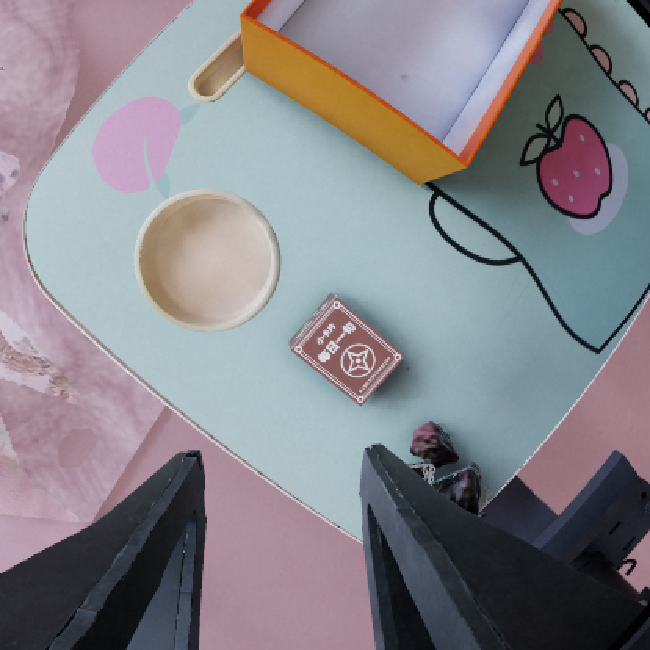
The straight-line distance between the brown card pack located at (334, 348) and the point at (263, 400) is 5.9 cm.
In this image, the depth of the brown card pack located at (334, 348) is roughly 24.8 cm.
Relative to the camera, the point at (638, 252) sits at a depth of 28.9 cm.
